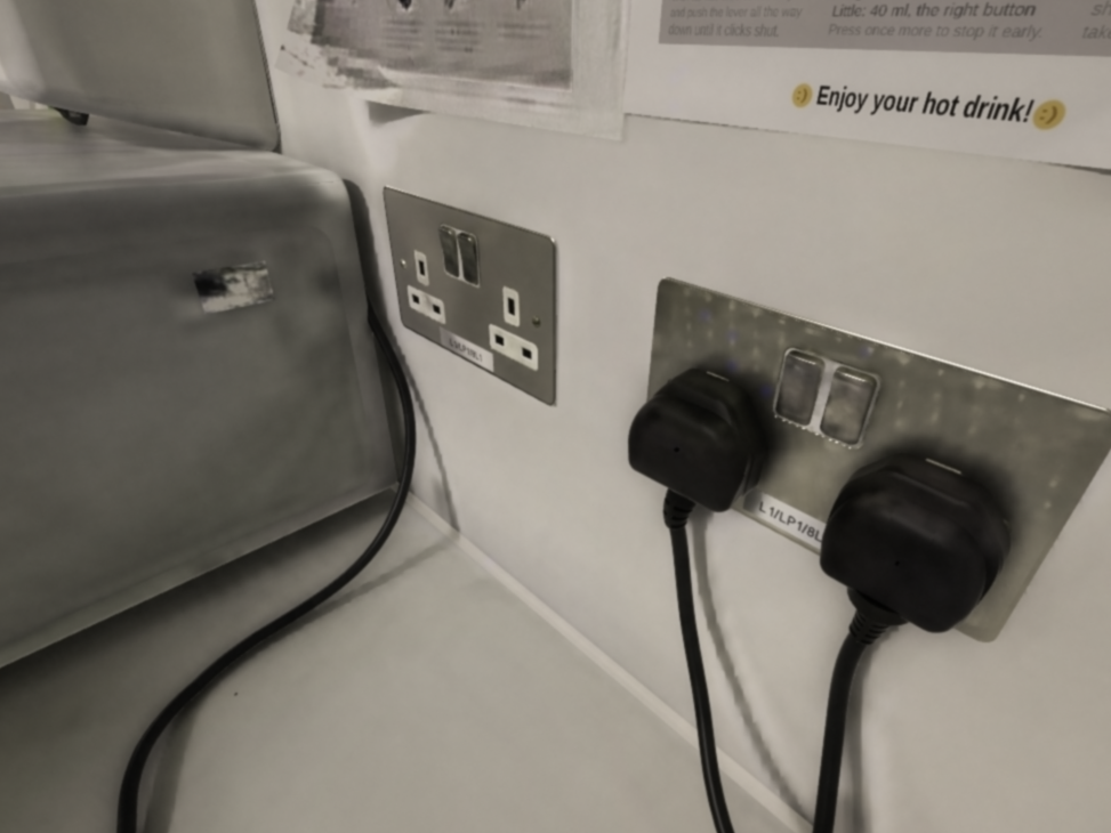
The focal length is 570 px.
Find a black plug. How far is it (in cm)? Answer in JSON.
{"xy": [909, 524], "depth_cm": 16.6}
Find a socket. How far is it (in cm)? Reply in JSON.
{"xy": [1019, 450], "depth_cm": 15.9}
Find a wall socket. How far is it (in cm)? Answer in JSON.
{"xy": [522, 301], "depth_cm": 28.3}
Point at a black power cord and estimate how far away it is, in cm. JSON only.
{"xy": [691, 646], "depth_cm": 25.5}
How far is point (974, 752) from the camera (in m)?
0.204
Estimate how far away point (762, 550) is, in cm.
23.8
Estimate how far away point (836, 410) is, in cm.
19.0
